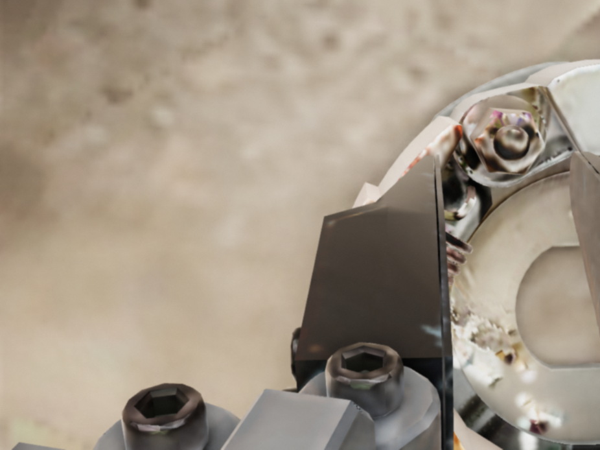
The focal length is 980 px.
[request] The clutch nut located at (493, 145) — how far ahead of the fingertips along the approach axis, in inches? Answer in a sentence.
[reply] The forward offset of the clutch nut located at (493, 145) from the gripper's fingertips along the gripper's pointing direction is 0.9 inches.
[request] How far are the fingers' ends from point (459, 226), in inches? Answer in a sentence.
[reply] Measured from the fingertips, point (459, 226) is 1.5 inches away.
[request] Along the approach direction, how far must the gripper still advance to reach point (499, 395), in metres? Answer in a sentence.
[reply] Along where the gripper points, the separation between its tips and point (499, 395) is 0.036 metres.
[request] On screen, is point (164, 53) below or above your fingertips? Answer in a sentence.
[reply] In the image, point (164, 53) is above the fingertips.
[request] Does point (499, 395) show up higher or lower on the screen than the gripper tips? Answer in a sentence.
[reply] In the frame, point (499, 395) appears lower than the gripper tips.
